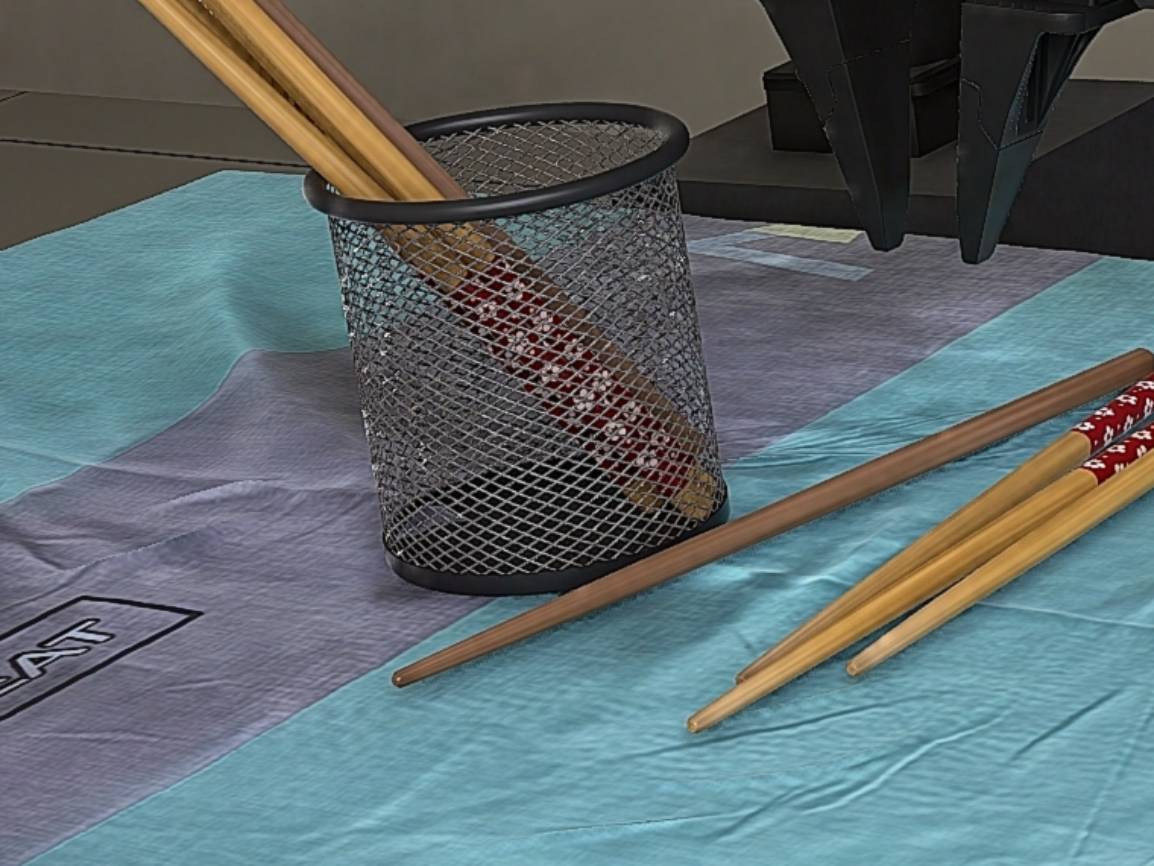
The black mesh cup is approximately 8.2 centimetres in width.
A string stretched from the plain brown chopstick located at (536, 619) to the wooden chopstick located at (277, 52) would measure 14.4 centimetres.
The z-distance from the camera to the wooden chopstick located at (277, 52) is 92.2 centimetres.
The range from the camera to the plain brown chopstick located at (536, 619) is 90.9 centimetres.
